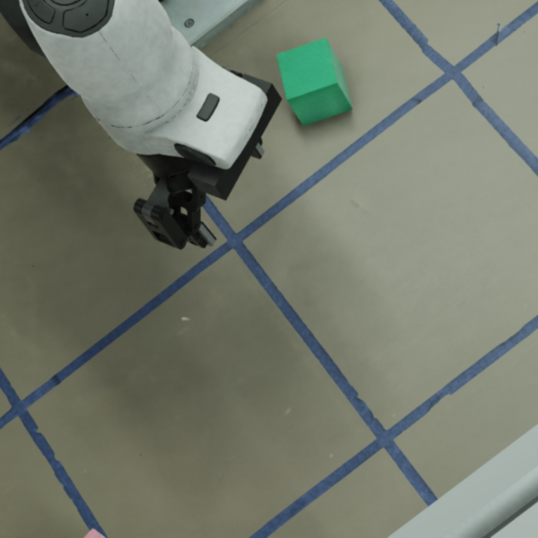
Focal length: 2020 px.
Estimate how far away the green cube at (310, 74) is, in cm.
181.0
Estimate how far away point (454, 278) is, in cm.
169.0
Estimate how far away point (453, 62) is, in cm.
177.5
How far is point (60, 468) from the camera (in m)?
1.743
